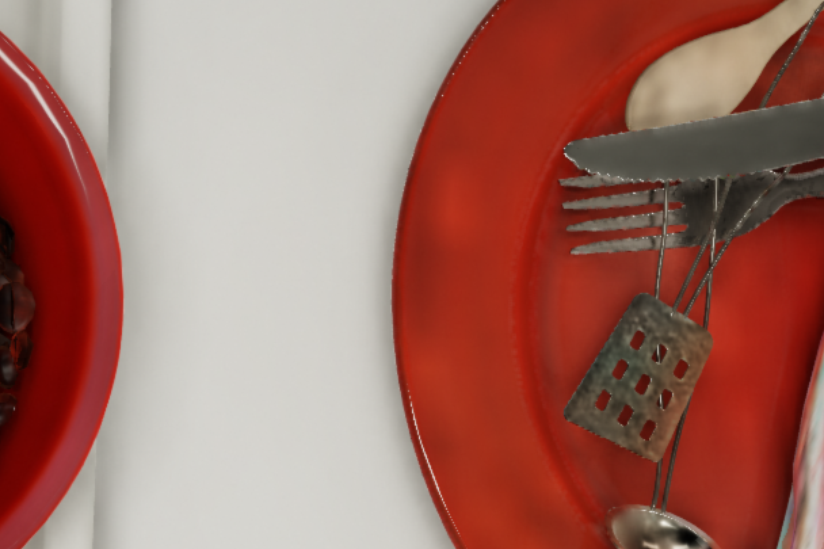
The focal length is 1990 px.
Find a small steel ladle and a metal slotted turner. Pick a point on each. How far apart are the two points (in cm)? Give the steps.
Small steel ladle: at (672, 541), depth ≈ 54.2 cm
Metal slotted turner: at (685, 347), depth ≈ 54.7 cm
Gap across the image ≈ 5.3 cm
Depth gap = 54.7 − 54.2 = 0.5 cm
Total distance = √(gap across the image² + depth gap²) = √(5.3² + 0.5²) = 5.3 cm
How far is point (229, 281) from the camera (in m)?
0.531
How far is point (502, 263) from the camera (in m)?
0.533
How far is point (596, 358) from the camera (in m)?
0.539
